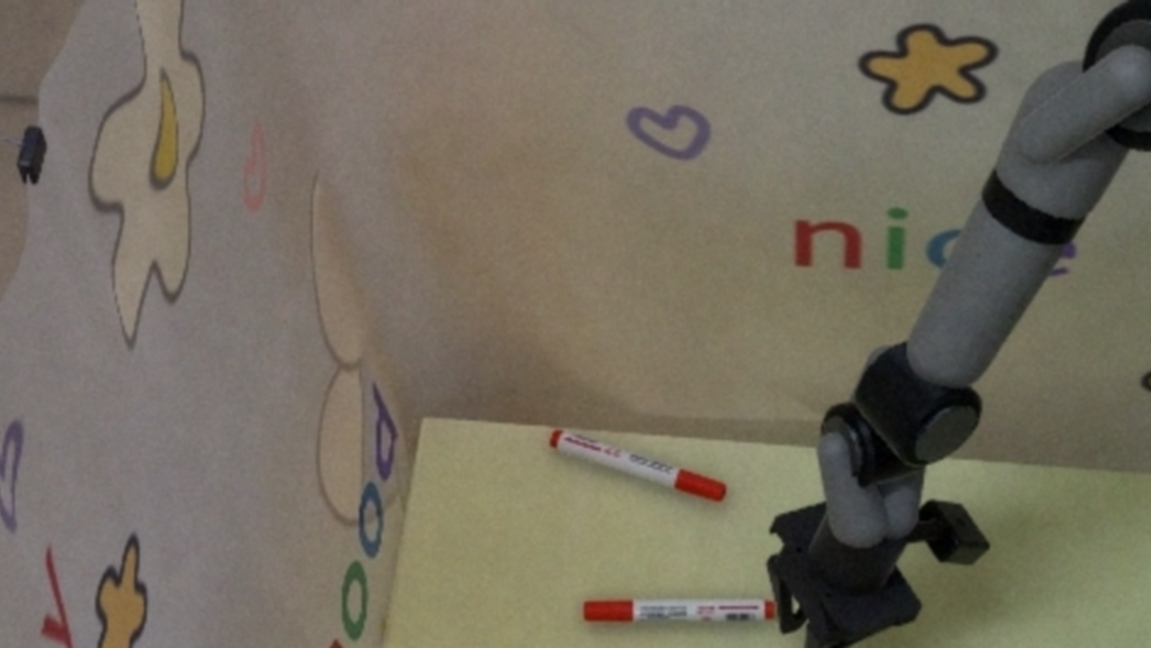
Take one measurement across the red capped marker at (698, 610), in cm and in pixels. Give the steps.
True size ~ 10.3 cm
Opposite edges: (632, 610), (774, 610)
Apparent size = 774 - 632 = 142 px
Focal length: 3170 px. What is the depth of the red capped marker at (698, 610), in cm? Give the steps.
Depth = focal length * true size / apparent size = 3170 * 10.3 / 142 = 229.9 cm
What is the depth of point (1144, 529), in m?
2.325
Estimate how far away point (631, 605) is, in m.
2.316
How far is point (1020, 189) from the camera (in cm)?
190.1
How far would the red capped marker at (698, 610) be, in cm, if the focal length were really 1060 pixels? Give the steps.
Depth = focal length * true size / apparent size = 1060 * 10.3 / 142 = 76.9 cm
